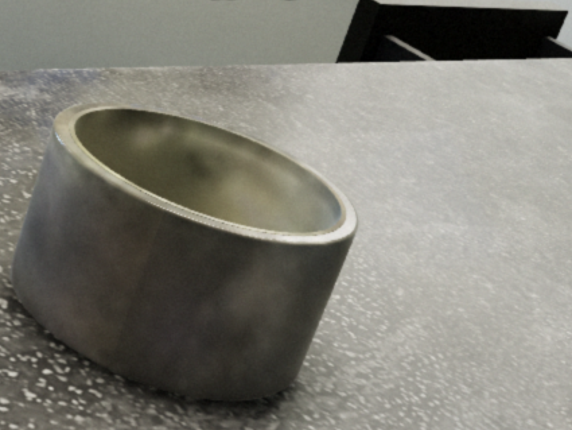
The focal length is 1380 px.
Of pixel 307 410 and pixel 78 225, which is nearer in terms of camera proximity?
pixel 78 225

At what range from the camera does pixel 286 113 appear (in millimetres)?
602

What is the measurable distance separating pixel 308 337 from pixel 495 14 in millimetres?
855

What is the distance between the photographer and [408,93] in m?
0.695

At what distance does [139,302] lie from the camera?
35.5 cm

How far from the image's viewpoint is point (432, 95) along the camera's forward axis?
2.322 ft

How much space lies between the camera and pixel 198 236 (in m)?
0.346

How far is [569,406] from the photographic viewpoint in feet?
1.441

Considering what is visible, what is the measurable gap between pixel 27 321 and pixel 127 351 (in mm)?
33

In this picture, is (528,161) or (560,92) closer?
(528,161)

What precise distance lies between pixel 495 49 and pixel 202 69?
65.0 centimetres

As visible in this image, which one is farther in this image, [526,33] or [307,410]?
[526,33]

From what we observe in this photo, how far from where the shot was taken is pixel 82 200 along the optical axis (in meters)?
0.357

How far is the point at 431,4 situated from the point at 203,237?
797mm

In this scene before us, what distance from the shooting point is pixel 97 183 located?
1.157ft

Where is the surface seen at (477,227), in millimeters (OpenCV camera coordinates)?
(77, 5, 556)

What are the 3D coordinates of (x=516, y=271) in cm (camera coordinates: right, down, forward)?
(8.8, 2.2, 52.7)
